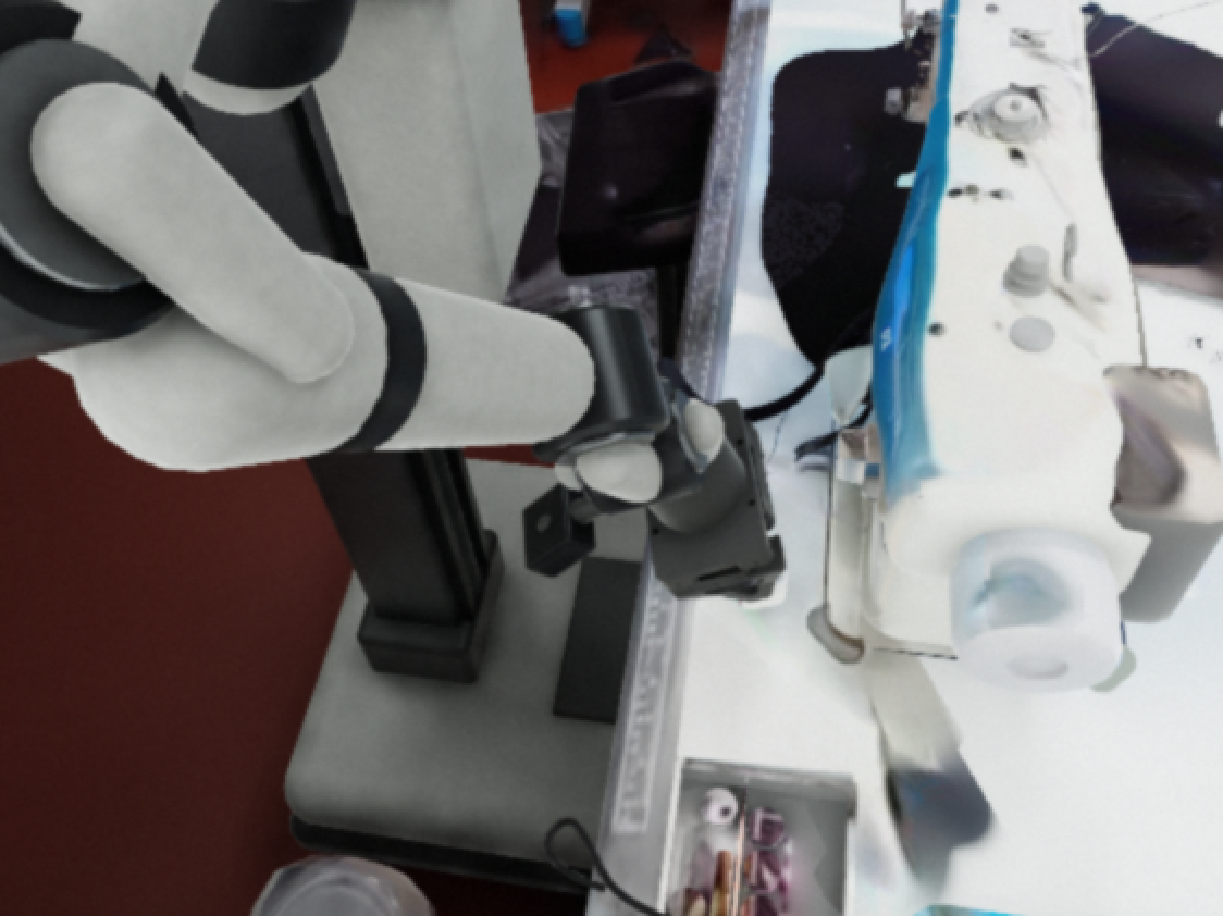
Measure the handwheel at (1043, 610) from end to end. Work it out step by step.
Actual size ≈ 7.5 cm
Edge pixels: (949, 610), (1118, 610)
Size in pixels = 1118 - 949 = 169 px
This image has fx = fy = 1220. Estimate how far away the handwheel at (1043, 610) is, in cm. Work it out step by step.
Depth = focal length · actual size / size in pixels = 1220 · 7.5 / 169 = 54.1 cm
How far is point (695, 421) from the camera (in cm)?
57.8
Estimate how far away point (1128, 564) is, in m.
0.59
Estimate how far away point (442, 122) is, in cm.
71.6
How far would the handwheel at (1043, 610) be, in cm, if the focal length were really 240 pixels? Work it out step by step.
Depth = focal length · actual size / size in pixels = 240 · 7.5 / 169 = 10.7 cm
